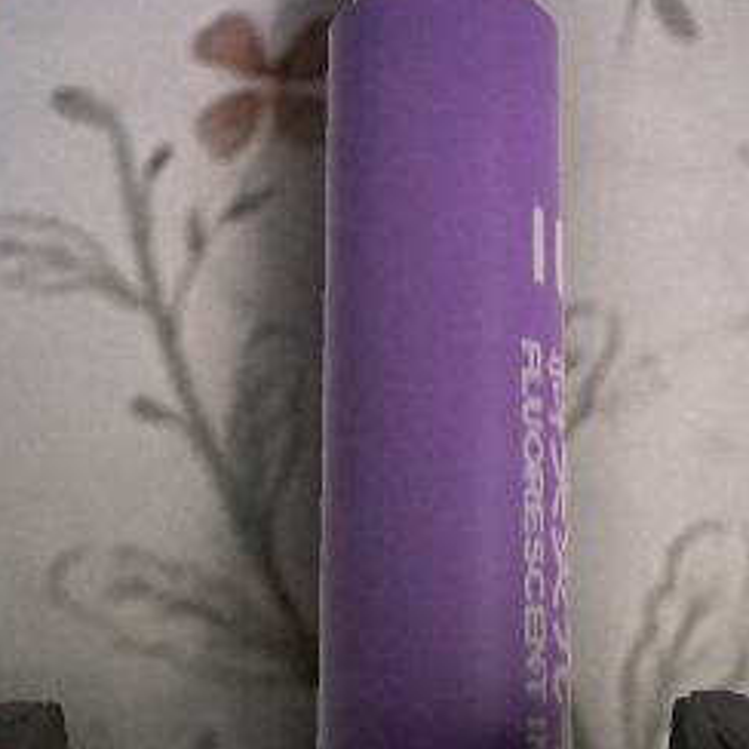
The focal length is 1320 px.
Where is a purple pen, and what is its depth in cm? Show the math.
Location: (461, 204)
Edge pixels: (322, 408), (564, 408)
Size in pixels = 564 - 322 = 242 px
True size ≈ 1.4 cm
Depth = focal length * true size / size in pixels = 1320 * 1.4 / 242 = 7.6 cm
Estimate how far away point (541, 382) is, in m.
0.08
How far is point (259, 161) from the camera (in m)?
0.09
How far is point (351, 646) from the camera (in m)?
0.07
